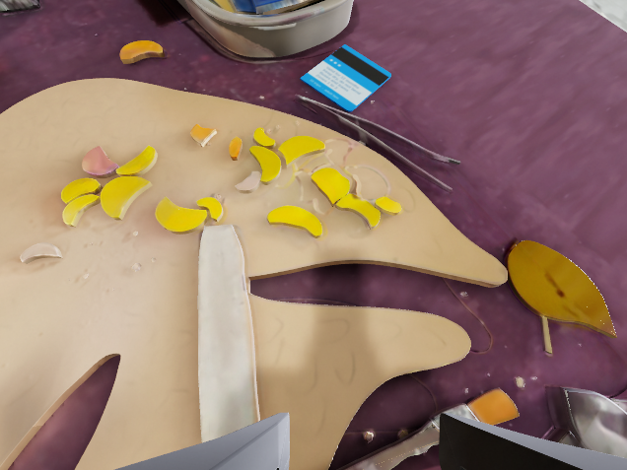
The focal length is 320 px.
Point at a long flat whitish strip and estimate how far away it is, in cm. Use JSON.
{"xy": [229, 313], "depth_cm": 16.3}
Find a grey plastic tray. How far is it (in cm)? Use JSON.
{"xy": [311, 32], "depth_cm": 23.8}
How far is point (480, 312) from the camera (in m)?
0.186
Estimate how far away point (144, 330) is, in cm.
16.2
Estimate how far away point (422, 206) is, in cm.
20.1
